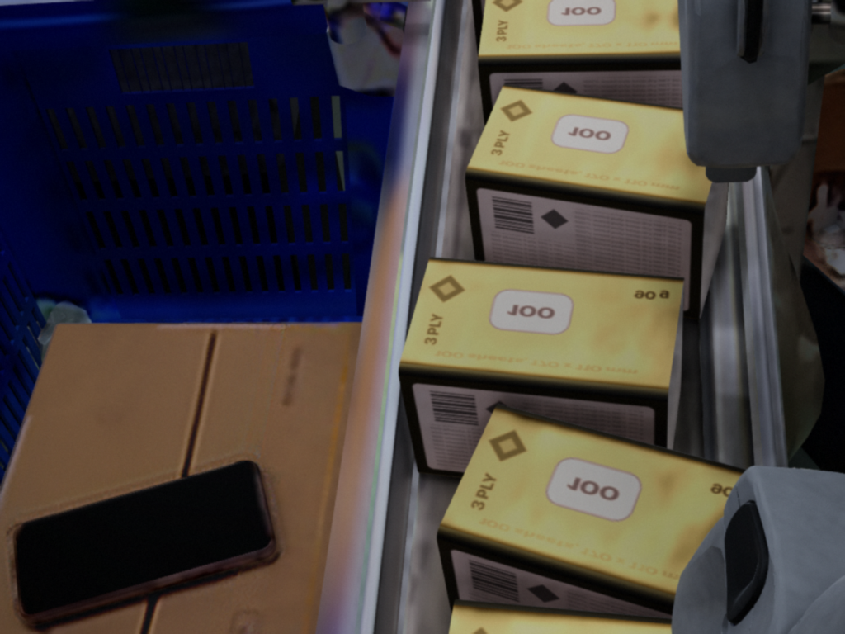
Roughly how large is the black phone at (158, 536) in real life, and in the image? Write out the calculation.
True span ≈ 16.6 cm
Edges: (16, 577), (268, 505)
Span in the image = sqrt((268 - 16)^2 + (577 - 505)^2) = 262 px
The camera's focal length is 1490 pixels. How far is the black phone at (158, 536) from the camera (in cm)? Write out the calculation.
Depth = focal length * true span / span in the image = 1490 * 16.6 / 262 = 94.4 cm
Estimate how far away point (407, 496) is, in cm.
68.9
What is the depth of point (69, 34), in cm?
127.8
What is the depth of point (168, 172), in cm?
150.9
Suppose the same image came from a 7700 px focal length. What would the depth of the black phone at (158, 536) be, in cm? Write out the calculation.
Depth = focal length * true span / span in the image = 7700 * 16.6 / 262 = 487.9 cm
